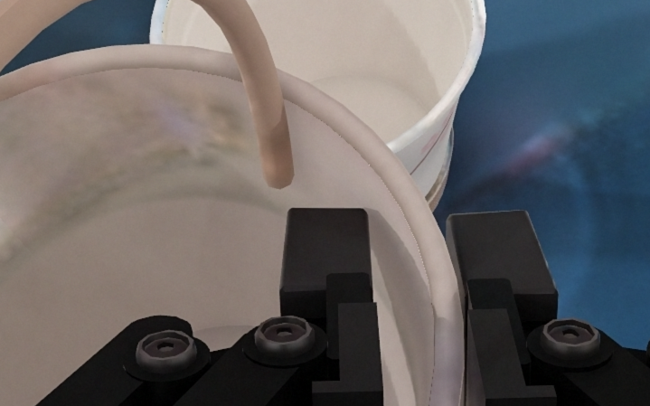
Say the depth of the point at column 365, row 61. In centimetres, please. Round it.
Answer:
About 33 cm
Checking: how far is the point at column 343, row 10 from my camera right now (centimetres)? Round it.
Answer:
About 32 cm
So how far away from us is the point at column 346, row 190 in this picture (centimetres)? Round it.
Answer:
About 14 cm
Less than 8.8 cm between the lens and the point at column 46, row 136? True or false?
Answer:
False
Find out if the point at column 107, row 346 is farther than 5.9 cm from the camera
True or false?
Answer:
True
